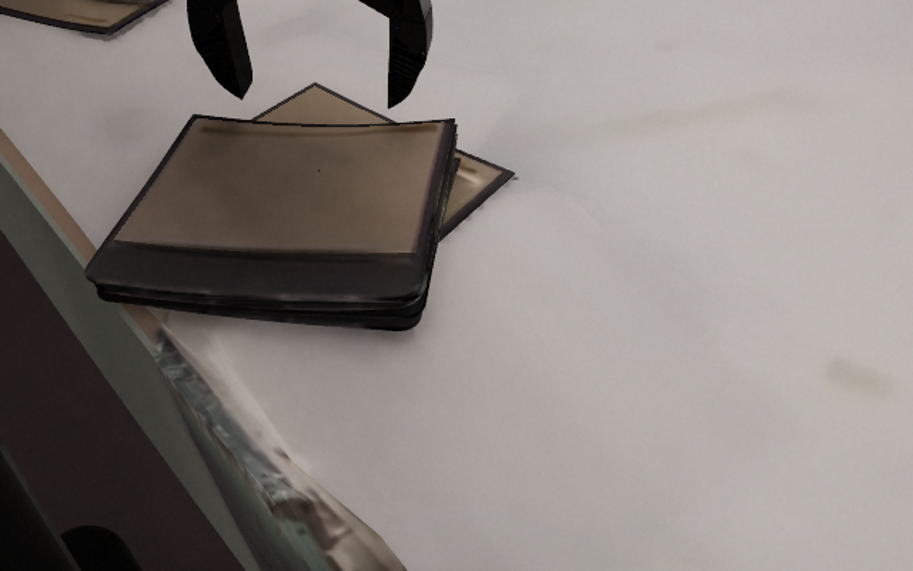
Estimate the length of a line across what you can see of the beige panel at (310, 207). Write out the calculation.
Actual span ≈ 18.6 cm
Endpoints: (129, 205), (436, 210)
Span in the image = √((436 - 129)² + (210 - 205)²) = 307 px
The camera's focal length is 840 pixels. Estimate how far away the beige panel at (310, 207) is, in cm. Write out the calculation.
Depth = focal length × actual span / span in the image = 840 × 18.6 / 307 = 50.9 cm
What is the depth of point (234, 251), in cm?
47.7
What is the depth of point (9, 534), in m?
0.46
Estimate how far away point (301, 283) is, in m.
0.46
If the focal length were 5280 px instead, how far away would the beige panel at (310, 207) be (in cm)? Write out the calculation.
Depth = focal length × actual span / span in the image = 5280 × 18.6 / 307 = 319.9 cm
